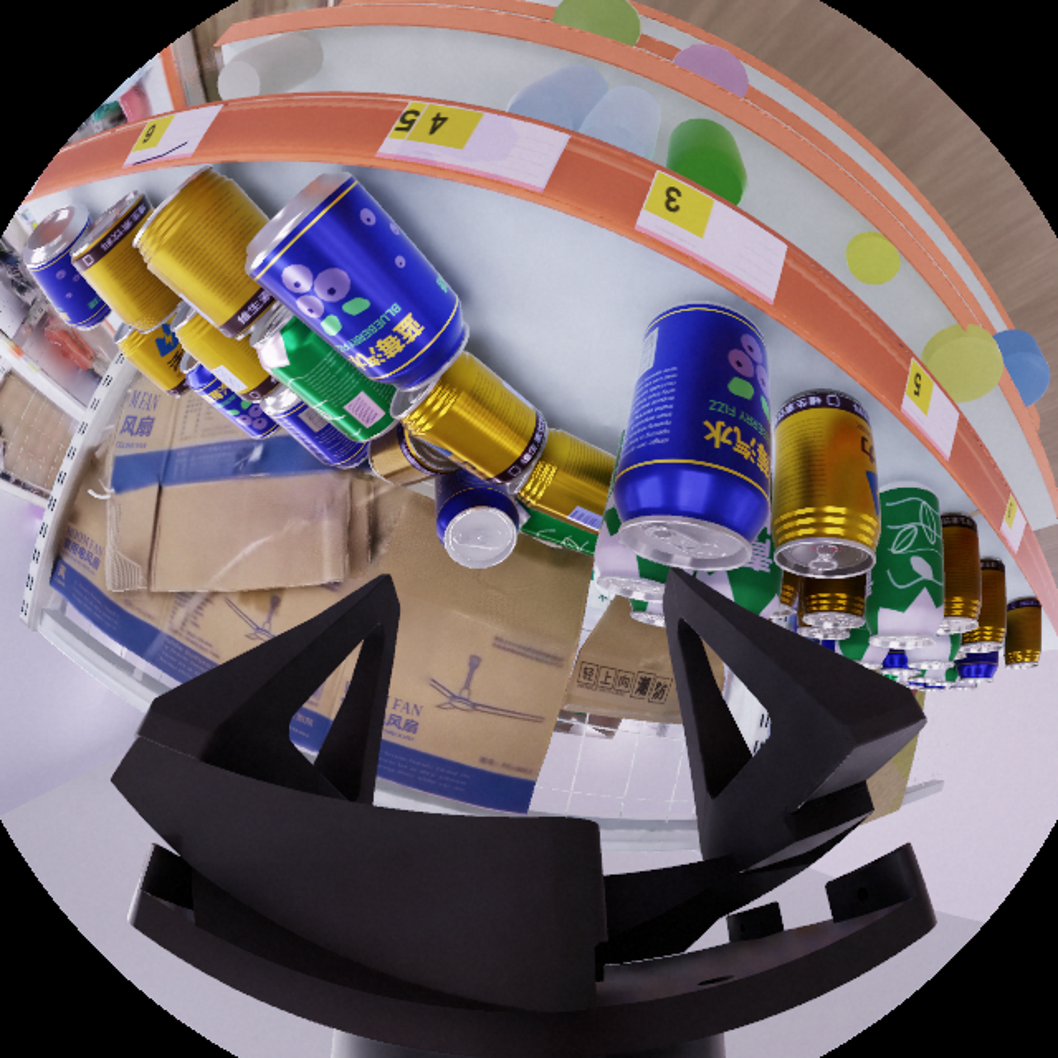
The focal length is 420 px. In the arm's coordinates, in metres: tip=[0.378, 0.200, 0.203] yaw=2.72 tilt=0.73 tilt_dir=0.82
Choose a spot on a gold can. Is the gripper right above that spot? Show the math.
Gold can: pixel (462, 394)
Where the gripper would land: (619, 260)
Offset right in the image ≈ -0.073 m
Offset up in the image ≈ -0.078 m
Image right, in the arm's axes = (cos(yaw), sin(yaw)) = (cos(2.72), sin(2.72)) = (-0.912, 0.409)
Image up, in the arm's axes = (-sin(yaw), cos(yaw)) = (-0.409, -0.912)
Move = offset right * image right + offset up * image up = -0.073 * (-0.912, 0.409) + (-0.078) * (-0.409, -0.912) = (0.098, 0.041) m
Target = tip + move = (0.378, 0.200) + (0.098, 0.041) = (0.476, 0.241) m
Distance to move = sqrt(0.098^2 + 0.041^2) = 0.106 m
Lined up (within 0.02 m)? 0.106 >= 0.02, so no
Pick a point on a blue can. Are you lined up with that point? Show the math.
Blue can: pixel (347, 235)
Where the gripper would land: (619, 260)
Offset right in the image ≈ -0.107 m
Offset up in the image ≈ 0.032 m
Image right, in the arm's axes = (cos(yaw), sin(yaw)) = (cos(2.72), sin(2.72)) = (-0.912, 0.409)
Image up, in the arm's axes = (-sin(yaw), cos(yaw)) = (-0.409, -0.912)
Move = offset right * image right + offset up * image up = -0.107 * (-0.912, 0.409) + 0.032 * (-0.409, -0.912) = (0.084, -0.073) m
Target = tip + move = (0.378, 0.200) + (0.084, -0.073) = (0.462, 0.127) m
Distance to move = sqrt(0.084^2 + (-0.073)^2) = 0.111 m
Lined up (within 0.02 m)? 0.111 >= 0.02, so no
